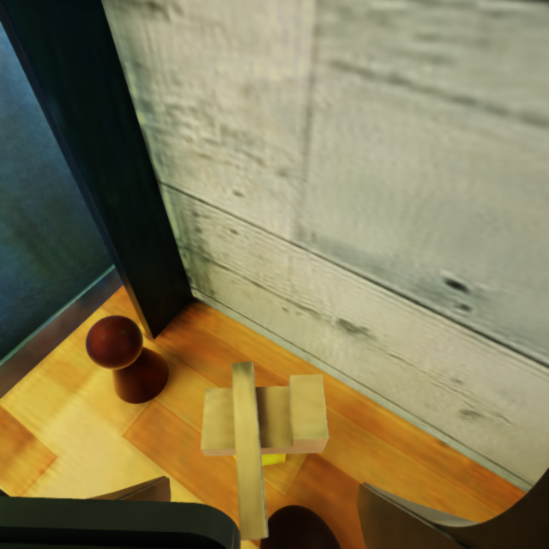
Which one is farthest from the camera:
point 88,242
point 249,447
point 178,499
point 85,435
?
point 88,242

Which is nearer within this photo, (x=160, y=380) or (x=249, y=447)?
(x=249, y=447)

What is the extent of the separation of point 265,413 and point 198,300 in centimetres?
14.5

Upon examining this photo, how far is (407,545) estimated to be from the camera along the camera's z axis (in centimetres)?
9.7

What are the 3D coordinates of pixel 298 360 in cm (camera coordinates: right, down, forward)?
(1.8, 6.3, 27.4)

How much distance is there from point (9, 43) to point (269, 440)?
0.293 meters

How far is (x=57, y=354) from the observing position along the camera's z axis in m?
0.277

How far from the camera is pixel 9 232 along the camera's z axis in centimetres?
28.4

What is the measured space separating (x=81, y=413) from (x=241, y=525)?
16.0 centimetres

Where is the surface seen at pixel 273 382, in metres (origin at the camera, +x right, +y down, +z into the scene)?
(-0.001, 0.076, 0.265)

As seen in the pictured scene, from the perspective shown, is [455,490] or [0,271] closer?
[455,490]

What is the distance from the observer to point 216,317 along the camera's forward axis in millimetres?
295

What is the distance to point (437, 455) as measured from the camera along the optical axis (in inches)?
9.31

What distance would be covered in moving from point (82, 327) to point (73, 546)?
11.33 inches

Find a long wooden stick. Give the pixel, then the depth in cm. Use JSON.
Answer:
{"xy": [255, 497], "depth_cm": 14.9}

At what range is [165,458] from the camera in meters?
0.236

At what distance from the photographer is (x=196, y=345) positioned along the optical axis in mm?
282

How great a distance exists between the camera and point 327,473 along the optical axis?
0.231m
